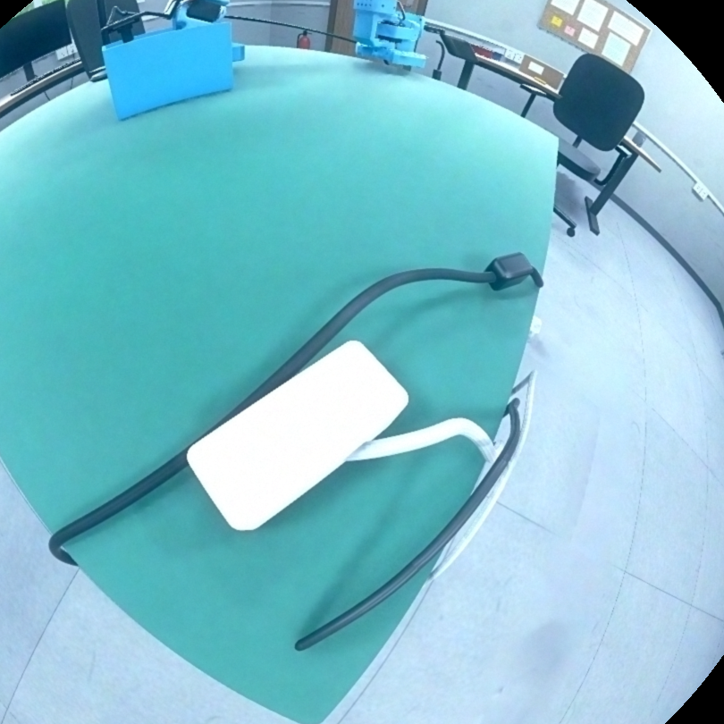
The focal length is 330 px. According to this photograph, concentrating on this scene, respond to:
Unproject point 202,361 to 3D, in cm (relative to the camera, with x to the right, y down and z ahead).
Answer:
(-5.2, -0.1, 9.9)

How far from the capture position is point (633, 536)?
2.831 feet

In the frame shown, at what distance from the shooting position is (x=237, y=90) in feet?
0.78

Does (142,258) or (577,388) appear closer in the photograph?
(142,258)

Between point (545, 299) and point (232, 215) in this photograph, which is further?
point (545, 299)

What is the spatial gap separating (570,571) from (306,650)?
3.799 ft

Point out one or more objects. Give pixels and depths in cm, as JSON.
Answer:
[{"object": "blue box", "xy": [140, 64], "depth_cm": 15.9}, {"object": "dark grey cable", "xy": [503, 458], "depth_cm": 8.0}, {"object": "white charger", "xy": [281, 464], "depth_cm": 7.1}, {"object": "thin white cable", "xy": [480, 520], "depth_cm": 8.5}]

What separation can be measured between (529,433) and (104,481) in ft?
3.68

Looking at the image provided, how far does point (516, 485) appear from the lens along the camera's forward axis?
886mm

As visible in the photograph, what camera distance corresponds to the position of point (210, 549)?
7.3 cm

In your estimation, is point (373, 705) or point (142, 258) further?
point (373, 705)

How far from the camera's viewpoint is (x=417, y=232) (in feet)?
0.50

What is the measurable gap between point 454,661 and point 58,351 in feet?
3.37

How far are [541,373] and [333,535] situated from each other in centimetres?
123.0

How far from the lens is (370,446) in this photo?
0.269 feet

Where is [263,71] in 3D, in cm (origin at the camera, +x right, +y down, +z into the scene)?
(-11.1, -36.9, 29.1)

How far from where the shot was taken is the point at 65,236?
0.12 m

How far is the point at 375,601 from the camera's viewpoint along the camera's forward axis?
6.5 cm
